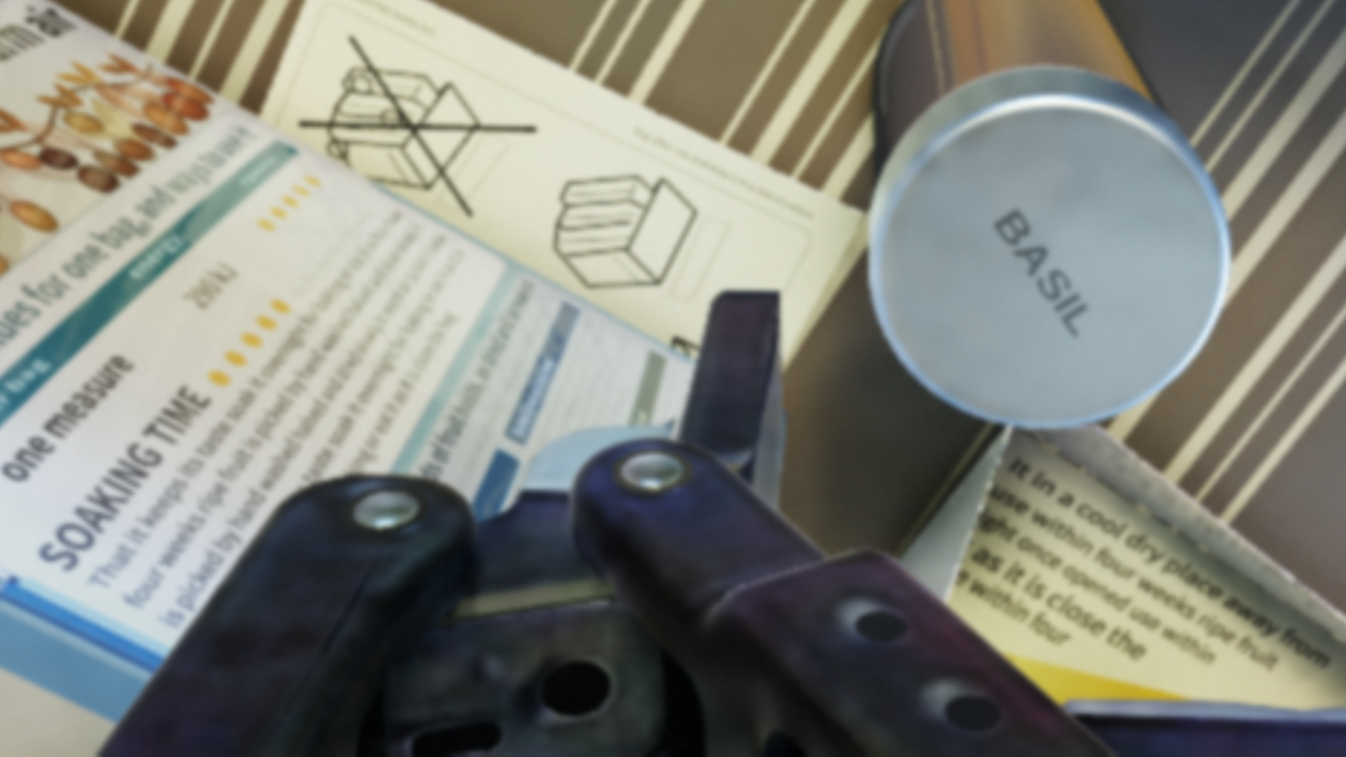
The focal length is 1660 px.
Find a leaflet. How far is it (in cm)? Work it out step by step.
Pixel: (435, 84)
Edges: (288, 47), (813, 303)
Size in the image = √((813 - 288)² + (303 - 47)²) = 584 px
Physical size ≈ 10.3 cm
Distance from the camera = focal length · physical size / size in the image = 1660 · 10.3 / 584 = 29.3 cm
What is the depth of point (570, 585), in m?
0.12
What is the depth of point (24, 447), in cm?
18.8
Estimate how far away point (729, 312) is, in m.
0.16
